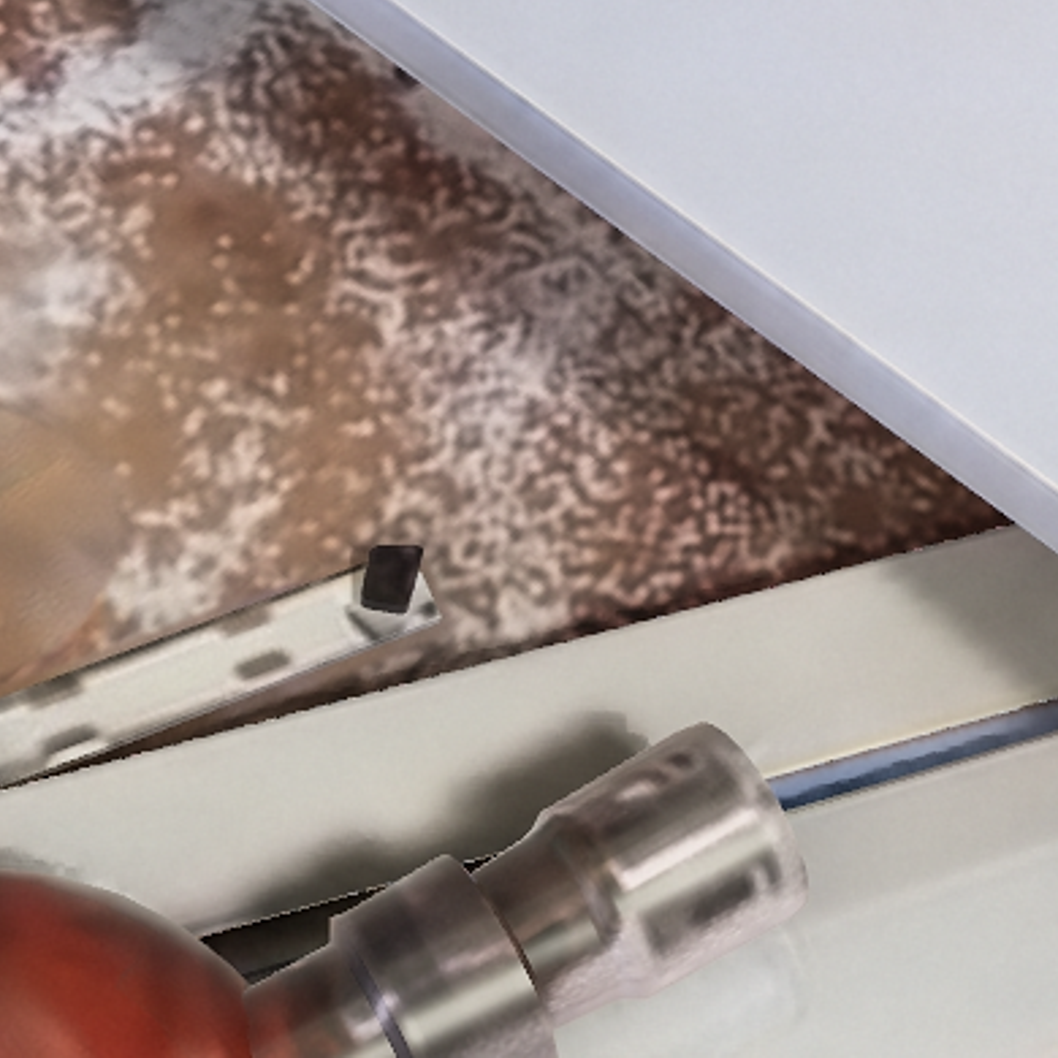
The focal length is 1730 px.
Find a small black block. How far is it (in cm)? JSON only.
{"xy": [386, 595], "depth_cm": 32.7}
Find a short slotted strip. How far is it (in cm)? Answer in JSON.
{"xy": [202, 676], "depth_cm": 32.1}
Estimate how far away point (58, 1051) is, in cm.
23.4
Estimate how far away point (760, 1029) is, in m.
0.304
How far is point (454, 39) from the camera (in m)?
0.289
